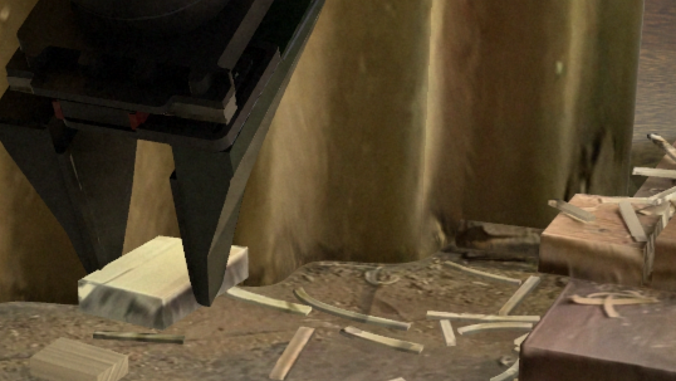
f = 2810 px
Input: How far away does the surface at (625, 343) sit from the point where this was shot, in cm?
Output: Depth: 103.5 cm.
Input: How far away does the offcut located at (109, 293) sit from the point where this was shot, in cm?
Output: Depth: 97.1 cm.
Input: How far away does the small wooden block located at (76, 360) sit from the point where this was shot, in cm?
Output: Depth: 123.4 cm.
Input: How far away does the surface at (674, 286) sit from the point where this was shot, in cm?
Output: Depth: 107.7 cm.
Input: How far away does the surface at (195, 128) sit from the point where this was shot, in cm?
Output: Depth: 91.7 cm.
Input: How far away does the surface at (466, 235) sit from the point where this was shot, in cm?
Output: Depth: 136.0 cm.
